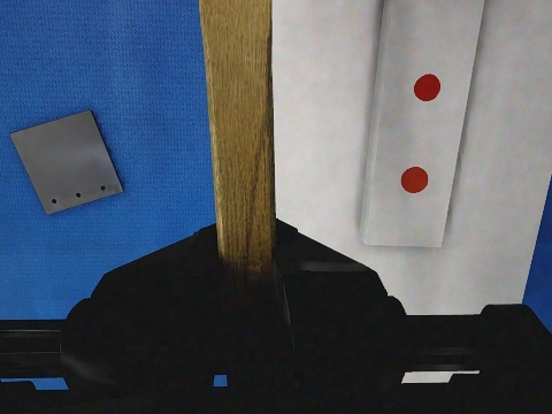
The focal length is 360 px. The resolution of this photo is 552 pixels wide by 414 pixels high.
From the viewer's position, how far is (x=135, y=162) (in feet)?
0.862

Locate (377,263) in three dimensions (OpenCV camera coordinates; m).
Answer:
(0.080, 0.045, 0.281)

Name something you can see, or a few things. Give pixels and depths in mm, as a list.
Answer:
- wooden hammer (248, 51): 106 mm
- thin plate (59, 175): 259 mm

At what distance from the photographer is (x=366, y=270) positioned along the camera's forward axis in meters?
0.093

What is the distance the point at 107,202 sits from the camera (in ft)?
0.884

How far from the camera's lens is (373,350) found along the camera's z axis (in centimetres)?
7.5

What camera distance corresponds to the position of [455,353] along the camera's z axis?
0.087m

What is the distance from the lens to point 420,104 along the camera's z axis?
0.767 ft

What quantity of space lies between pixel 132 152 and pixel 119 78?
52mm

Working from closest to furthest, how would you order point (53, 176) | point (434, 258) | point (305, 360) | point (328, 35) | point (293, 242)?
point (305, 360)
point (293, 242)
point (328, 35)
point (53, 176)
point (434, 258)

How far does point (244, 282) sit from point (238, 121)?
0.163 feet

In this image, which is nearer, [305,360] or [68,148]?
[305,360]

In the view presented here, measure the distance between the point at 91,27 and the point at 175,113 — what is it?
7.7 cm

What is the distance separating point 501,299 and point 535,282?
43mm

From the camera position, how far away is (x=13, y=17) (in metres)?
0.232

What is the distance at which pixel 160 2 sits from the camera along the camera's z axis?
0.236 metres

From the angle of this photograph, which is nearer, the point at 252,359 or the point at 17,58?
the point at 252,359

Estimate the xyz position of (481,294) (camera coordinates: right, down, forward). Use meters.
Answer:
(0.167, 0.072, 0.295)
